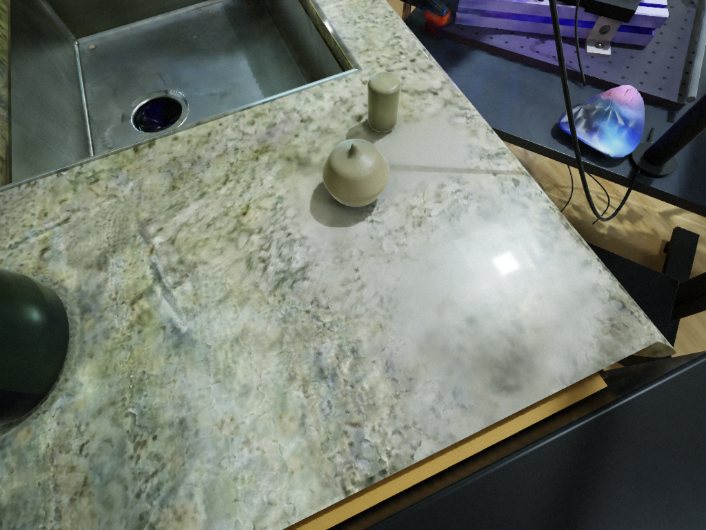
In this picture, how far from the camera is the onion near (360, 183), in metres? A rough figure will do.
about 0.27 m
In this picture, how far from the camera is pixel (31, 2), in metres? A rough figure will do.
about 0.57 m
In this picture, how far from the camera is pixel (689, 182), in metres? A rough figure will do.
about 0.44 m
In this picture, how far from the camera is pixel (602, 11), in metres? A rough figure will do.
about 0.50 m
